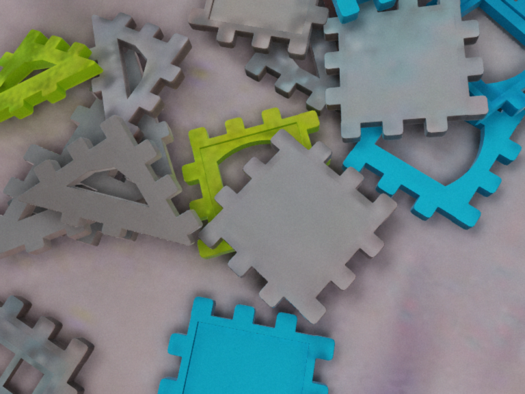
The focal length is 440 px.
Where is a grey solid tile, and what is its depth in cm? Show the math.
Location: (406, 51)
Endpoints: (326, 73), (483, 63)
Span in the image = √((483 - 326)² + (73 - 63)²) = 157 px
True span ≈ 5.4 cm
Distance from the camera = focal length × true span / span in the image = 440 × 5.4 / 157 = 15.1 cm
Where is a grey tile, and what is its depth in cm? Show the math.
Location: (133, 215)
Endpoints: (73, 160), (202, 226)
Span in the image = √((202 - 73)² + (226 - 160)²) = 145 px
True span ≈ 5.0 cm
Distance from the camera = focal length × true span / span in the image = 440 × 5.0 / 145 = 15.2 cm
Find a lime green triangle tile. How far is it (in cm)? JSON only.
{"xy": [65, 76], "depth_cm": 16.6}
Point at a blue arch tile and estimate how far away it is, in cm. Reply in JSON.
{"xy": [493, 144], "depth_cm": 15.5}
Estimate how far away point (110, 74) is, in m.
0.168
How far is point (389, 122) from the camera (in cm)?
15.3
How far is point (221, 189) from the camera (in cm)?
15.4
